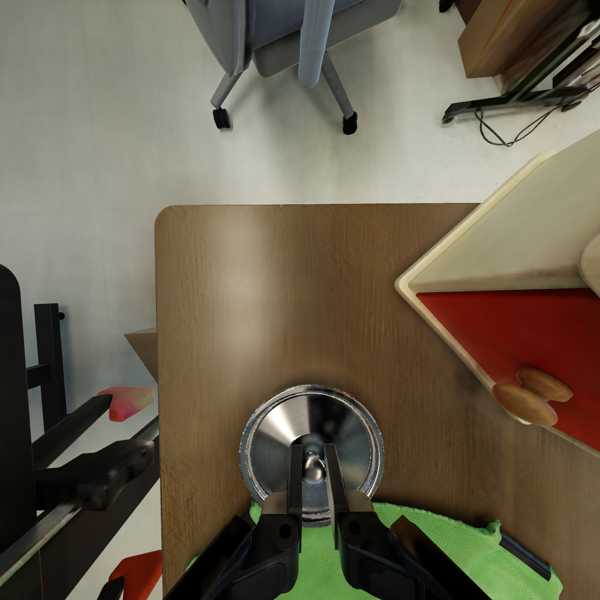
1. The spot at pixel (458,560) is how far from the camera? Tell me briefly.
About 14.5 cm.
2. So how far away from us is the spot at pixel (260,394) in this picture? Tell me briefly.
Around 15.1 cm.
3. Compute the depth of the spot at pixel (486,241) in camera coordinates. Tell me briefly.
The depth is 10.1 cm.
